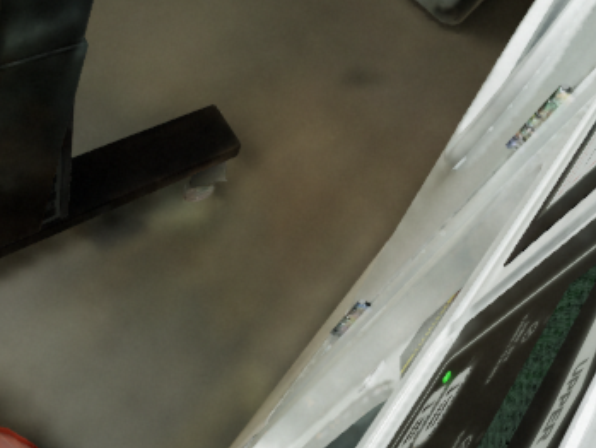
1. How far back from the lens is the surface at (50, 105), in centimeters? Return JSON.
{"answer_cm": 94}
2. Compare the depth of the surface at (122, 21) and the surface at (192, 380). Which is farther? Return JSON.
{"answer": "surface at (122, 21)"}
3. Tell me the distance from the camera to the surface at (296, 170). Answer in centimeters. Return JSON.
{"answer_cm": 146}
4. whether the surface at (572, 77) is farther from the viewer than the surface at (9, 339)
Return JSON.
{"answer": false}
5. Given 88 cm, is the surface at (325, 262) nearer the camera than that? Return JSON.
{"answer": false}
